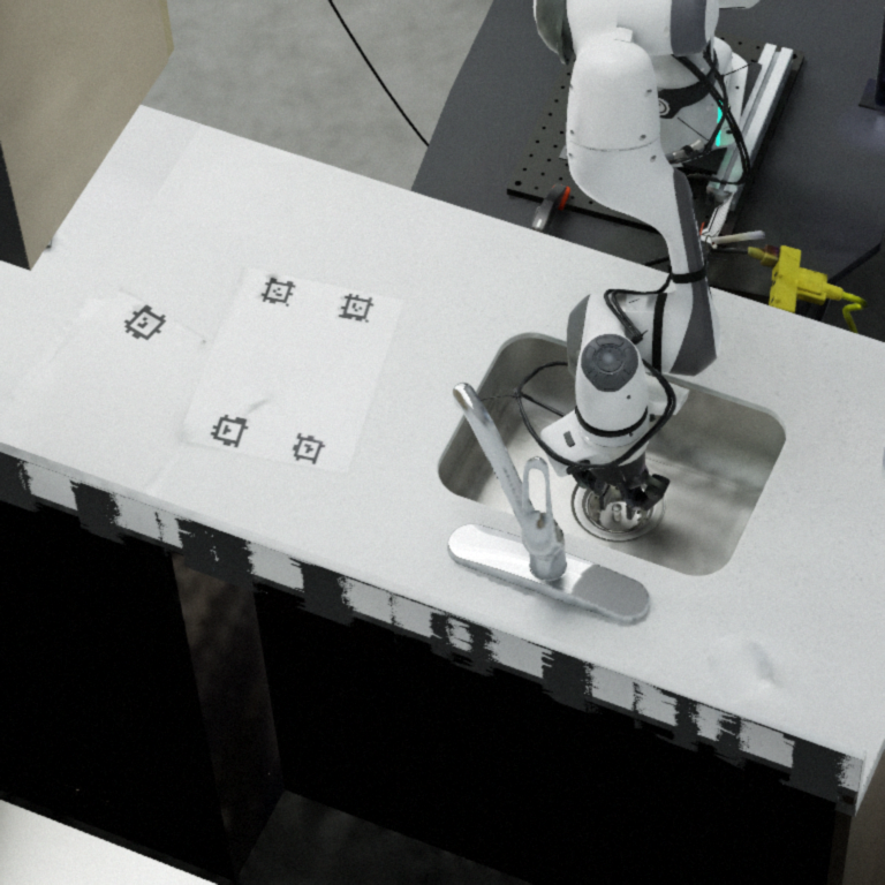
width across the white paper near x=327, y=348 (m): 0.22
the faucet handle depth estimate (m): 3.65
